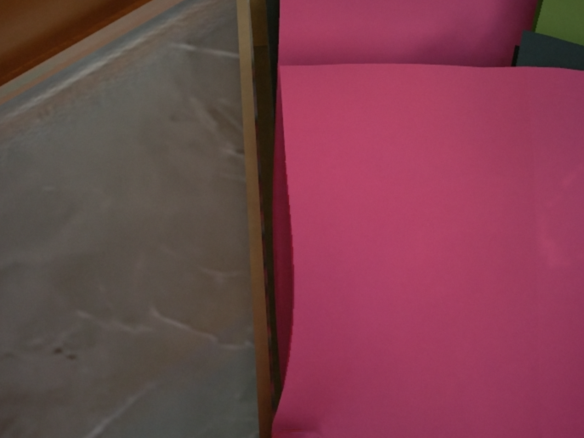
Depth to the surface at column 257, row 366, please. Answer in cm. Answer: 12.6 cm.
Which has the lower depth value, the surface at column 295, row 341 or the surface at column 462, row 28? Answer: The surface at column 295, row 341.
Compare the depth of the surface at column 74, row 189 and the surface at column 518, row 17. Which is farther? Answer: The surface at column 74, row 189.
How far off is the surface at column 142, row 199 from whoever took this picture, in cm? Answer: 19.7 cm.
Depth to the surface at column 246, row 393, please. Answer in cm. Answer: 17.5 cm.
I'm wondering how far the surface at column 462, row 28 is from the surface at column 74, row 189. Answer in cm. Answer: 13.5 cm.
